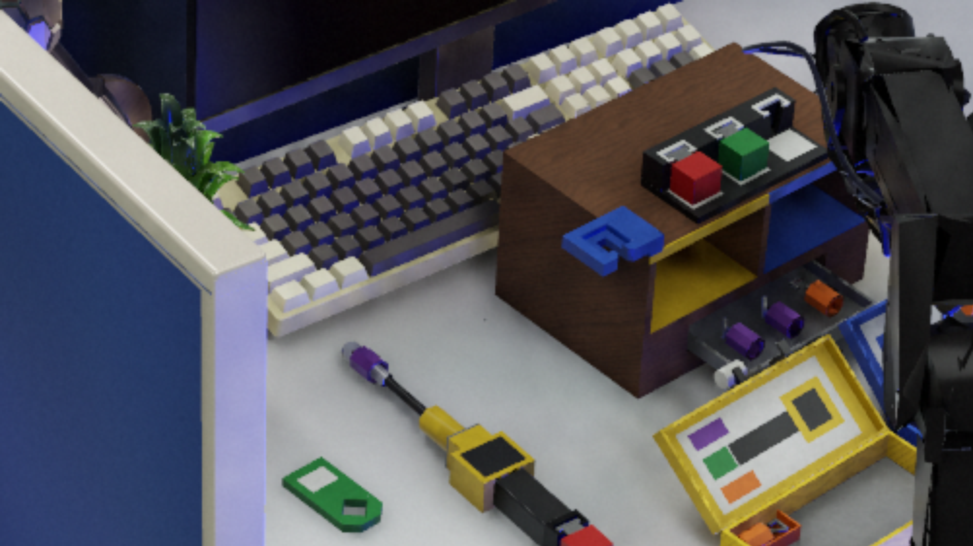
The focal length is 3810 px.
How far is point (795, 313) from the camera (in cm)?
258.1
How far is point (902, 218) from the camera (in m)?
2.00
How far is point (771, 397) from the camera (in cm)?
249.4
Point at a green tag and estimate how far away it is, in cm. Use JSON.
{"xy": [323, 480], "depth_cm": 246.7}
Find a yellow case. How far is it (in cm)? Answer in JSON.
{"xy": [851, 529], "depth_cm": 247.0}
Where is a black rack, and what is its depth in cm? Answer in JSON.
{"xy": [773, 125], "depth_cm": 259.3}
